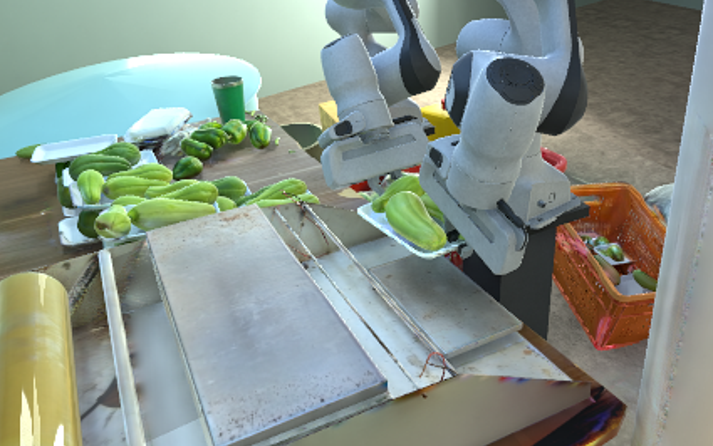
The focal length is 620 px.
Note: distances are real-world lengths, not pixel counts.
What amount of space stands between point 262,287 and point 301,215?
320mm

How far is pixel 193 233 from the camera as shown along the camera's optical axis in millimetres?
1009

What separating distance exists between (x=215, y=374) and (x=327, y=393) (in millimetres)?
136

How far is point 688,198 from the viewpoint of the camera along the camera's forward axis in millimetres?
627

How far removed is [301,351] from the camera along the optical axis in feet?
2.40

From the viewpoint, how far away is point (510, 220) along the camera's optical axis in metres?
0.78

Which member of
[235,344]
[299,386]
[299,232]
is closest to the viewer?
[299,386]

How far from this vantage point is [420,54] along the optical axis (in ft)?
3.48

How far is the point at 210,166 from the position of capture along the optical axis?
1.67 m

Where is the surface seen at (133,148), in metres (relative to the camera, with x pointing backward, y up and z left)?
(-1.477, 0.177, 0.528)

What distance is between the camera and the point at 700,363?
0.70 meters

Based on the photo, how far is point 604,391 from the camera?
0.84 metres

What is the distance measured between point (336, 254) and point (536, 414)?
0.53 metres

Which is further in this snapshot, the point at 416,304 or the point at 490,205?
the point at 416,304

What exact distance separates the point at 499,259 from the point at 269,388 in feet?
1.08

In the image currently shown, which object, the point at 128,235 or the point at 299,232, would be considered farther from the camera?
the point at 299,232

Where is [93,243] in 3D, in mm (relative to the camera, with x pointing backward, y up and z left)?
(-1325, -44, 555)

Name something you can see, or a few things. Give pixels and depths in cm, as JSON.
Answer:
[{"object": "light green chayote", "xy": [398, 210], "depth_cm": 93.8}]
